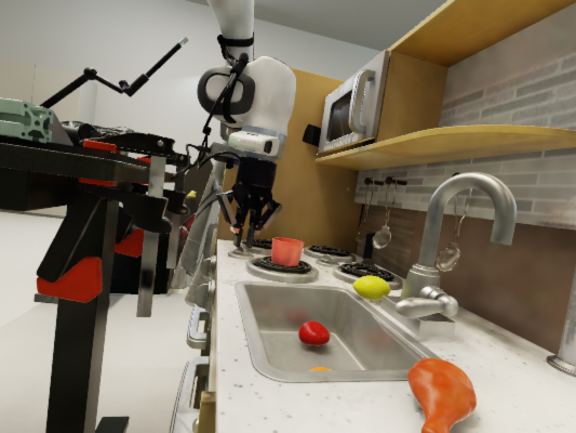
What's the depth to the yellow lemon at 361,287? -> Approx. 458 mm
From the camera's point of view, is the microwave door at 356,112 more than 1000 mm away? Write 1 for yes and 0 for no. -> 0
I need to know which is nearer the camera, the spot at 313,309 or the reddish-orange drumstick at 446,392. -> The reddish-orange drumstick at 446,392
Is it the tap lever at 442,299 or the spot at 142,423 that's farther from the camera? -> The spot at 142,423
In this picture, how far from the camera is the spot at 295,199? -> Approx. 846 mm
